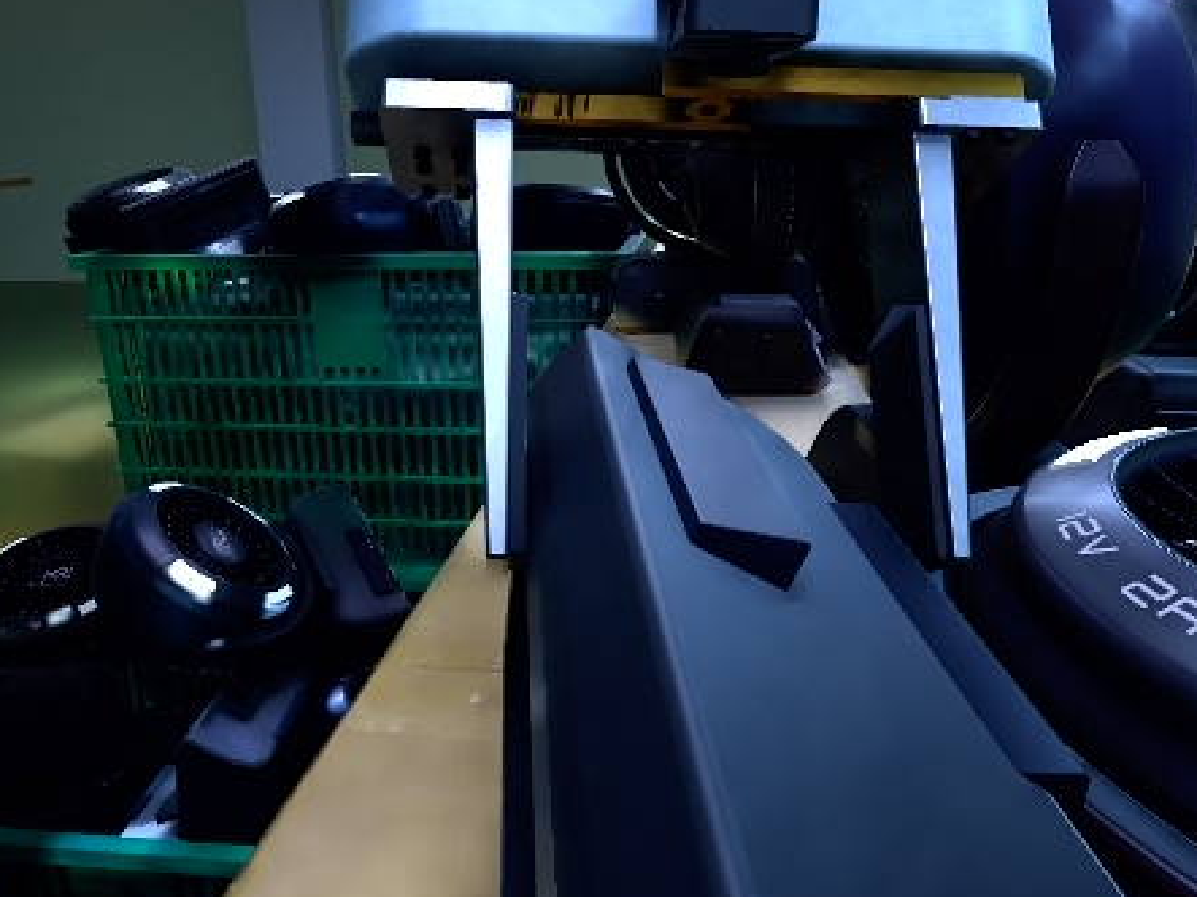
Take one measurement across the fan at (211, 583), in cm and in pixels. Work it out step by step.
True size ≈ 26.9 cm
Endpoints: (91, 583), (399, 583)
Apparent size = 399 - 91 = 308 px
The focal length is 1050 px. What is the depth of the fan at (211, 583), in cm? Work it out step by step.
Depth = focal length × true size / apparent size = 1050 × 26.9 / 308 = 91.7 cm
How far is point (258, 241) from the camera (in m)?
1.391
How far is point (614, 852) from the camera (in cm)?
10.2
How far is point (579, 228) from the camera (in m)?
1.265
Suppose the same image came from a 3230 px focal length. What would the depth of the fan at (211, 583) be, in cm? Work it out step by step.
Depth = focal length × true size / apparent size = 3230 × 26.9 / 308 = 282.1 cm
